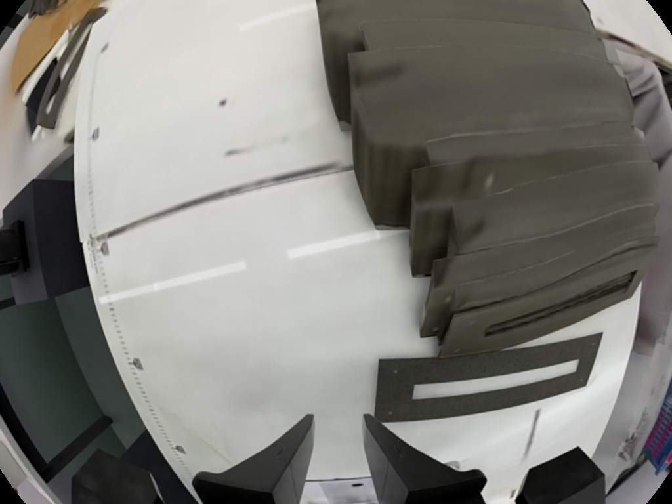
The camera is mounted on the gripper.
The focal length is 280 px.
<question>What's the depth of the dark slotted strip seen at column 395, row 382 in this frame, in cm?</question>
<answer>16.4cm from the camera.</answer>
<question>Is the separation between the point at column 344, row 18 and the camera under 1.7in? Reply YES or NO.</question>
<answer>NO</answer>
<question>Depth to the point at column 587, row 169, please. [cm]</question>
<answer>The point at column 587, row 169 sits about 10.9cm away.</answer>
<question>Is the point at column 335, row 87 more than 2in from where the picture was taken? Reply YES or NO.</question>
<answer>YES</answer>
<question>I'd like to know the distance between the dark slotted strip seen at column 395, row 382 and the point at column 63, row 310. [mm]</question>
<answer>approx 1800mm</answer>
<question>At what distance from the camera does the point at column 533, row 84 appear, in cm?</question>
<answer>Close to 9.9cm.</answer>
